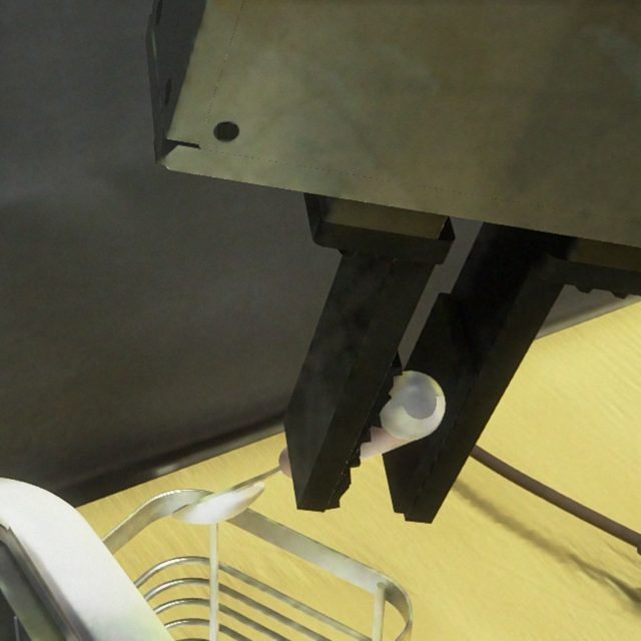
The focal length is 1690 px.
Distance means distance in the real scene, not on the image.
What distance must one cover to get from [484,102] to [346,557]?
0.27 metres

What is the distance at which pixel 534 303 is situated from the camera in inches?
13.55

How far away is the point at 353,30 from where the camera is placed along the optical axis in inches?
11.22

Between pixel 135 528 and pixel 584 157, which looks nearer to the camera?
pixel 584 157

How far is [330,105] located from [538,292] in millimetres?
71

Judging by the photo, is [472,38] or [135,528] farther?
[135,528]

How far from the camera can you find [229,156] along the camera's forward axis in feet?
0.98

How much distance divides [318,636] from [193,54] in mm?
322

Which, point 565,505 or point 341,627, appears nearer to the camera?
point 341,627

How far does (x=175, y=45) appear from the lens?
0.977ft

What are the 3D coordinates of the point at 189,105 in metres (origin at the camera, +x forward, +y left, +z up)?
(0.291, 0.023, 0.037)

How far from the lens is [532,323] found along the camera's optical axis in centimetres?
34.8

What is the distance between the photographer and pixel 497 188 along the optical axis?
0.31m

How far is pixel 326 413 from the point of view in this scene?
0.36m

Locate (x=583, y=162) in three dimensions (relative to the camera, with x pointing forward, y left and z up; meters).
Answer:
(0.311, -0.049, 0.029)

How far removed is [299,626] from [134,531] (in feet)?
0.21

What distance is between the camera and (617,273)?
0.34 metres
